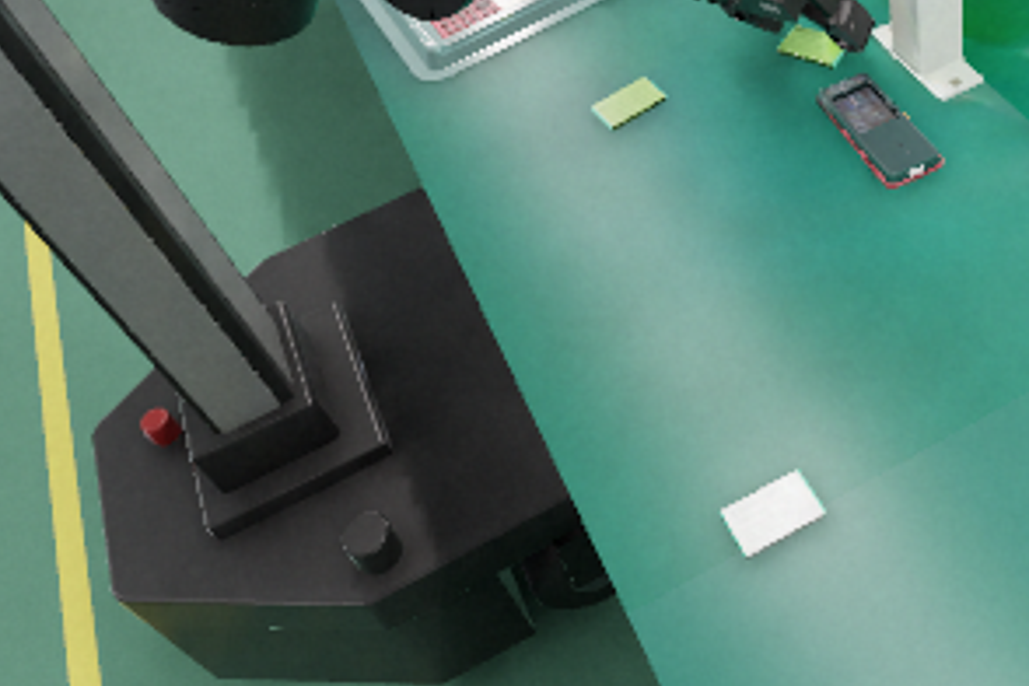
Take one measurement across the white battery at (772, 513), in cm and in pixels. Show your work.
Physical size: about 5.4 cm
Endpoints: (734, 535), (811, 492)
Size in pixels = sqrt((811 - 734)^2 + (535 - 492)^2) = 88 px
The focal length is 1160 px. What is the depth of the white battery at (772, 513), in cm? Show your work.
Depth = focal length * physical size / size in pixels = 1160 * 5.4 / 88 = 71.2 cm
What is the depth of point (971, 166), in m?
0.881
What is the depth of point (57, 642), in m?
1.612
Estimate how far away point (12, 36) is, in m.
0.928
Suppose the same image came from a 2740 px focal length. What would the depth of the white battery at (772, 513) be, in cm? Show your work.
Depth = focal length * physical size / size in pixels = 2740 * 5.4 / 88 = 168.1 cm
